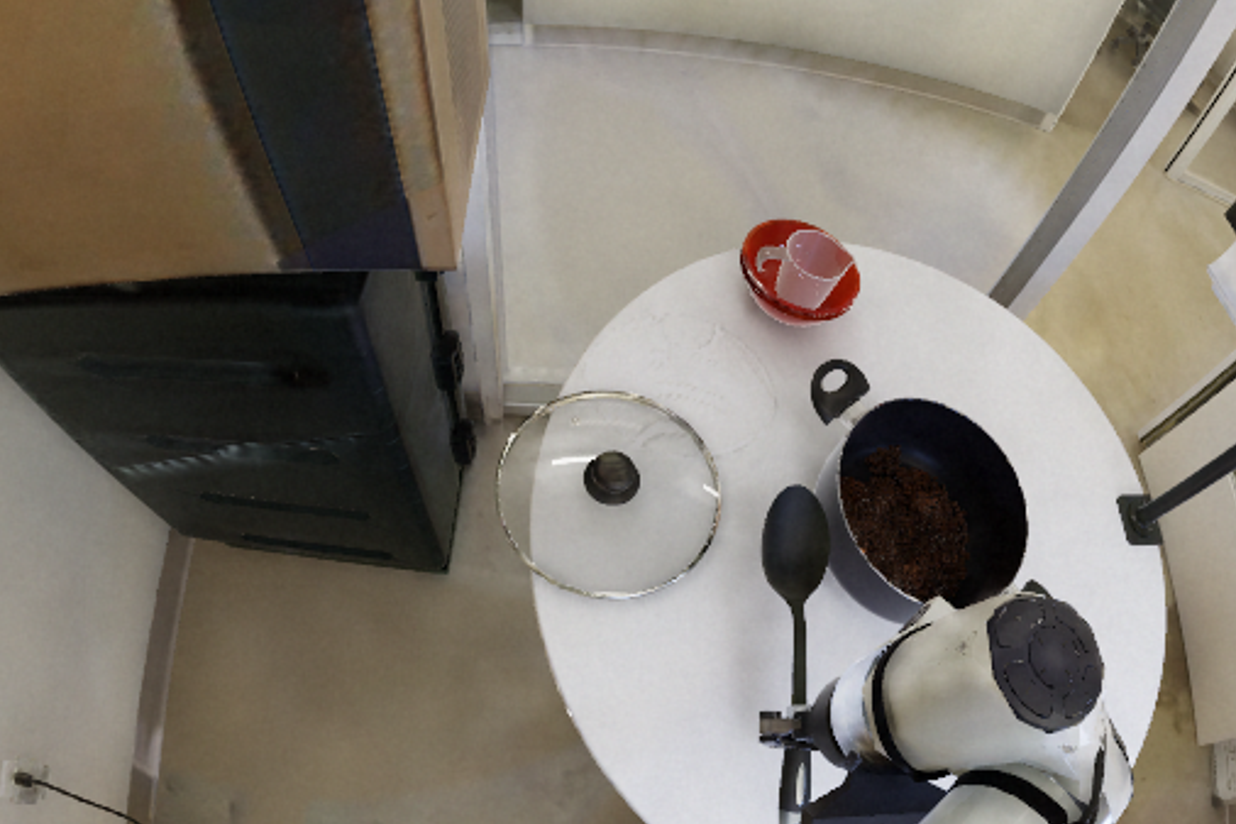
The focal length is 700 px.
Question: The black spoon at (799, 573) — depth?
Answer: 25.6 inches

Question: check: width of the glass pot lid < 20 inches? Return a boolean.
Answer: True

